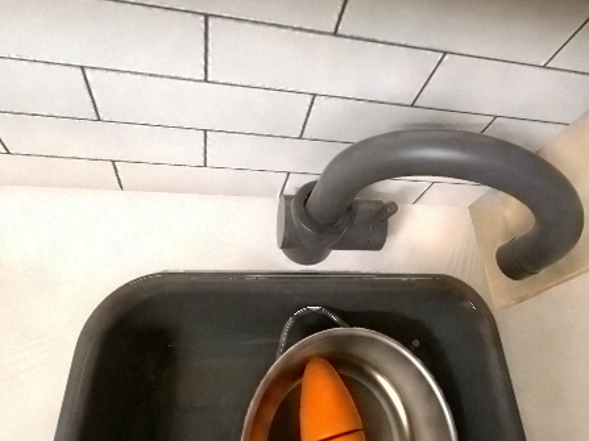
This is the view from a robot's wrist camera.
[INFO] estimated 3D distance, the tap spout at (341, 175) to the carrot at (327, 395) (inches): 5.8
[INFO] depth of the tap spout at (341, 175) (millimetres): 189
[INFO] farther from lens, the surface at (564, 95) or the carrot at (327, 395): carrot at (327, 395)
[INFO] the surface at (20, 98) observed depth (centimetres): 19.6
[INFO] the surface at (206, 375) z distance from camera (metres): 0.301
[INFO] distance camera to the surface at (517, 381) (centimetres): 27.0
